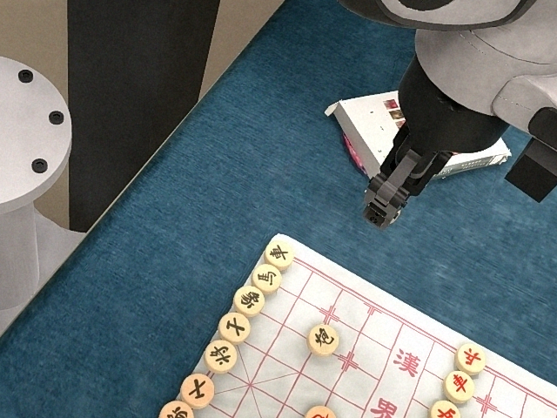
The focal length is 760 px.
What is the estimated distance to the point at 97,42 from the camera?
973mm

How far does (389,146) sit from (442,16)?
1.227 ft

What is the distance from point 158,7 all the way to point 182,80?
19.8cm

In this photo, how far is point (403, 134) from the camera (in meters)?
0.508

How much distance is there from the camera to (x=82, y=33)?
97.6 cm

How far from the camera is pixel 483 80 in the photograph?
0.412 metres

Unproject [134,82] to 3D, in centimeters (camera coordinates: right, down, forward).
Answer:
(-18.9, -16.6, 99.6)

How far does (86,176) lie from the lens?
125.1cm

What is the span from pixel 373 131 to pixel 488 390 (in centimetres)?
25.8

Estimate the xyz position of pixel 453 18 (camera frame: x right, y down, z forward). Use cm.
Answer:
(8.1, -8.7, 34.5)

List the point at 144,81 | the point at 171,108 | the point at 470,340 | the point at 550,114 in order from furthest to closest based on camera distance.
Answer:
the point at 171,108
the point at 144,81
the point at 470,340
the point at 550,114

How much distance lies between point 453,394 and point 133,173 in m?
0.698

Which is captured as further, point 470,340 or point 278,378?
point 470,340

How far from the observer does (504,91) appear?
41.2cm

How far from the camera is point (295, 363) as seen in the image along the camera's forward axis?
23.66 inches

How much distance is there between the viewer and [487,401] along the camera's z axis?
0.623 metres

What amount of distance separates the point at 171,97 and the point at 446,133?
65.6 cm

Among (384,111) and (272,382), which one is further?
(384,111)

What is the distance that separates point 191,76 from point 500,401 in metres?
0.655

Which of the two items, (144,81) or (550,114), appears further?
(144,81)

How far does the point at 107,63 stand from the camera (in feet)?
3.265

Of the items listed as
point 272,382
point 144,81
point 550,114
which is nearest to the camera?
point 550,114

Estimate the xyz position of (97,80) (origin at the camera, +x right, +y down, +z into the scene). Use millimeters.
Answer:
(-246, -175, 1035)
